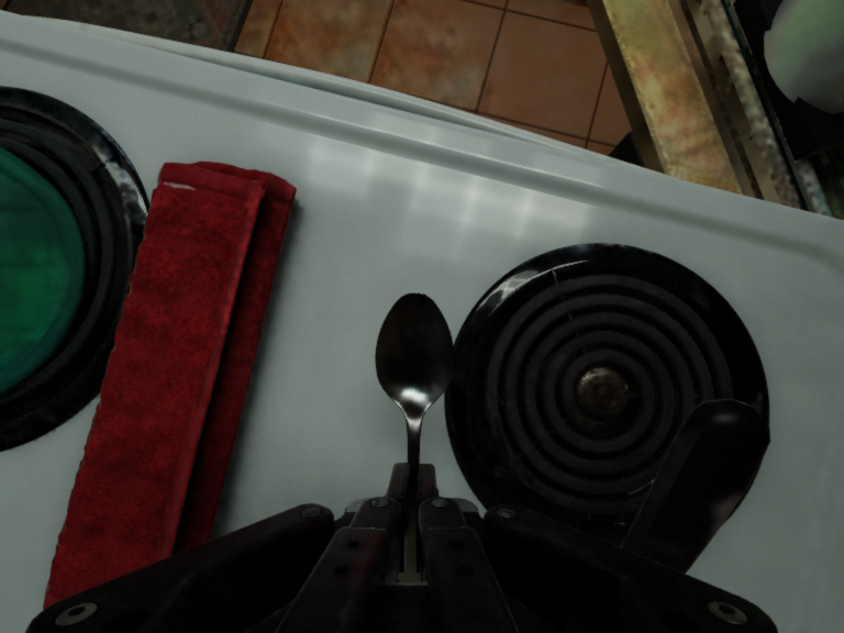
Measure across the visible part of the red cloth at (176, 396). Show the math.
Actual size ≈ 7.8 cm
Edges: (104, 376), (241, 414)
Apparent size = √((241 - 104)² + (414 - 376)²) = 142 px
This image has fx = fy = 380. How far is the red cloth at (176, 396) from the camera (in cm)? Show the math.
Depth = focal length × actual size / apparent size = 380 × 7.8 / 142 = 20.9 cm
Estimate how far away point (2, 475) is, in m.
0.238
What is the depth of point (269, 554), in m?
0.088
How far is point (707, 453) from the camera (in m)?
0.140
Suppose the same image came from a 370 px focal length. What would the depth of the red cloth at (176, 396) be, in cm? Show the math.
Depth = focal length × actual size / apparent size = 370 × 7.8 / 142 = 20.3 cm
